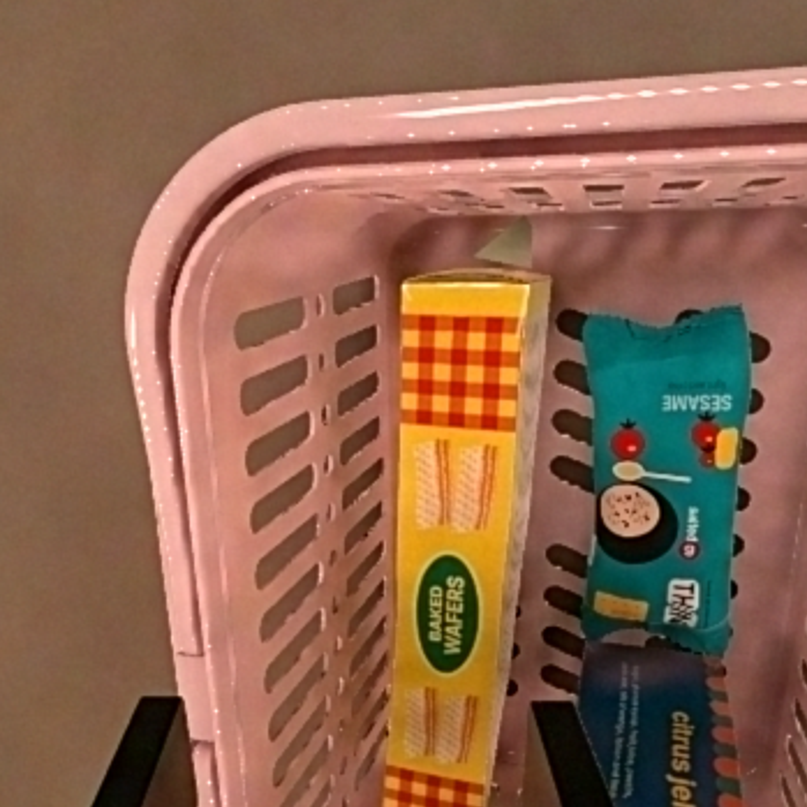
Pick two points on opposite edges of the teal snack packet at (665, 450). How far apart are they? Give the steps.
Actual size ≈ 11.9 cm
Edge pixels: (664, 637), (667, 326)
Size in pixels = √((667 − 664)² + (637 − 326)²) = 311 px
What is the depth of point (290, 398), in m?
0.239
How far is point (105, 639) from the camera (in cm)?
42.1
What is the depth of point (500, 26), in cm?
28.1
